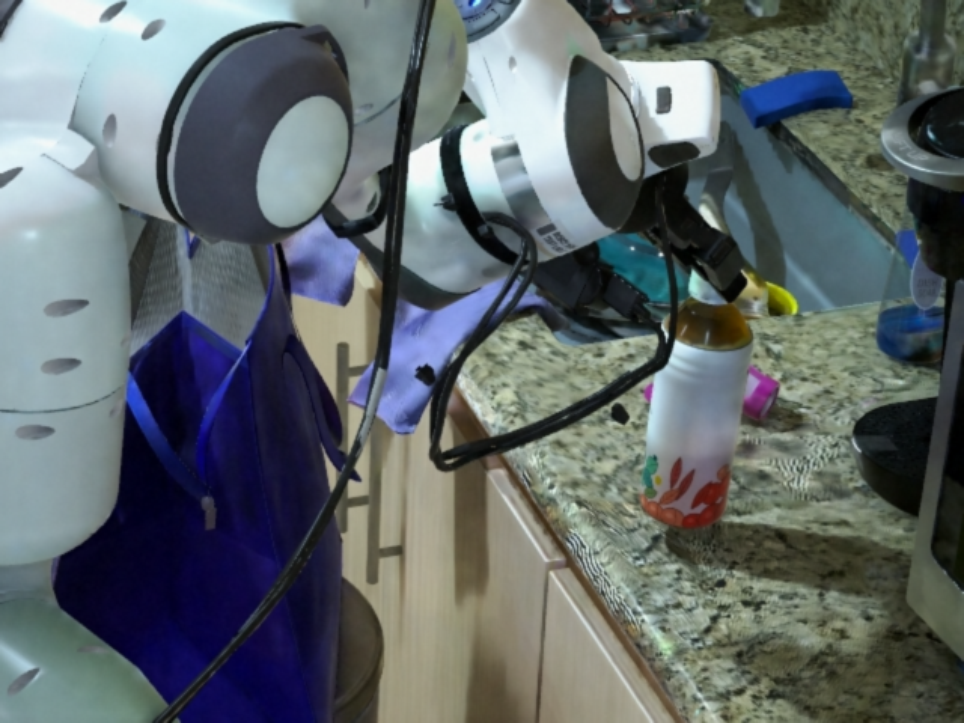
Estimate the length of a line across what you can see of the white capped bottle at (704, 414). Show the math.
True size ≈ 6.5 cm
Edge pixels: (650, 405), (740, 420)
Apparent size = √((740 − 650)² + (420 − 405)²) = 91 px
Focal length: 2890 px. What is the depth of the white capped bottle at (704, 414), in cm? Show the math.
Depth = focal length × true size ÷ apparent size = 2890 × 6.5 ÷ 91 = 206.4 cm
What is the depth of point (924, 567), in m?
1.996
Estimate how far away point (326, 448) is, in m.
2.119
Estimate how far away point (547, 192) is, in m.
1.736
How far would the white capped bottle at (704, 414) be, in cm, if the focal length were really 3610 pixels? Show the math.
Depth = focal length × true size ÷ apparent size = 3610 × 6.5 ÷ 91 = 257.9 cm
